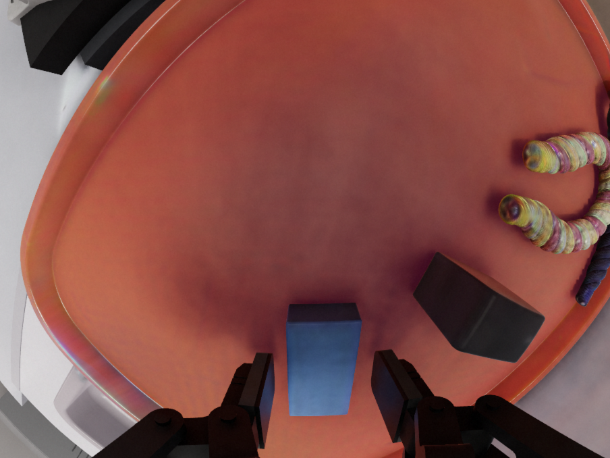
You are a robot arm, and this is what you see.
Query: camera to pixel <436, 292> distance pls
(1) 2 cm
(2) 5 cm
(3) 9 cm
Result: (3) 9 cm
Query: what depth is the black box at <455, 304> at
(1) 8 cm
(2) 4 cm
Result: (1) 8 cm
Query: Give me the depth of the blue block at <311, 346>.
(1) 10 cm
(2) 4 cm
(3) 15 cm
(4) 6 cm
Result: (1) 10 cm
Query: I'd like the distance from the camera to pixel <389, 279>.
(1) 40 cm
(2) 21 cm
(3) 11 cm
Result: (3) 11 cm
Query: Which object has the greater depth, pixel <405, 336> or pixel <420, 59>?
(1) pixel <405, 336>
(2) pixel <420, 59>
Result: (1) pixel <405, 336>
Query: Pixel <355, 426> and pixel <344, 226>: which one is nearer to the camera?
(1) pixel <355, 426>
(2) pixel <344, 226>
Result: (2) pixel <344, 226>
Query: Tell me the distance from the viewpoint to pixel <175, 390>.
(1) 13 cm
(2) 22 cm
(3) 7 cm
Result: (1) 13 cm
